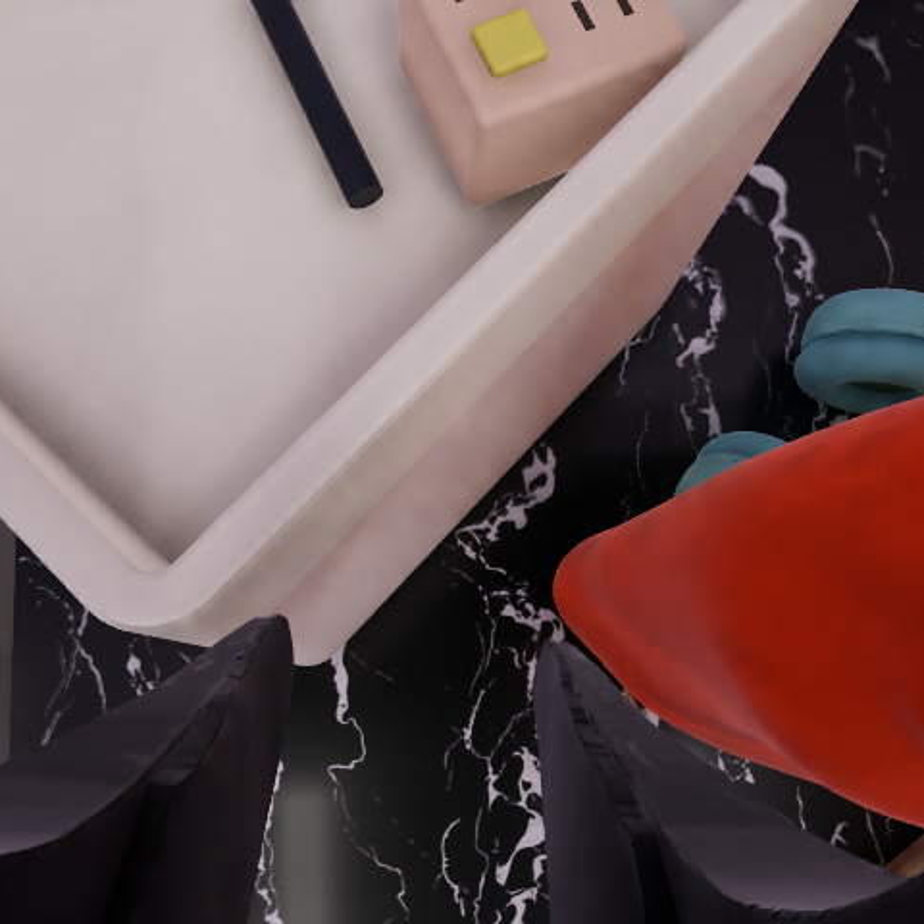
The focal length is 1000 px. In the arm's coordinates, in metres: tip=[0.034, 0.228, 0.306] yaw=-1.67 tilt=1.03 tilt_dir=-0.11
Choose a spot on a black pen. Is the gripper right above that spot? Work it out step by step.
Black pen: pixel (270, 16)
Going straight down, the gripper lands at: (416, 667)
Error right in the image ≈ -0.047 m
Error up in the image ≈ 0.159 m
Image right, in the arm's axes = (cos(yaw), sin(yaw)) = (cos(-1.67), sin(-1.67)) = (-0.099, -0.995)
Image up, in the arm's axes = (-sin(yaw), cos(yaw)) = (0.995, -0.099)
Move = error right * image right + error up * image up = -0.047 * (-0.099, -0.995) + 0.159 * (0.995, -0.099) = (0.163, 0.031) m
Goal = tip + move = (0.034, 0.228) + (0.163, 0.031) = (0.197, 0.259) m
Length of the move = sqrt(0.163^2 + 0.031^2) = 0.166 m
Lined up (within 0.02 m)? 0.166 >= 0.02, so no
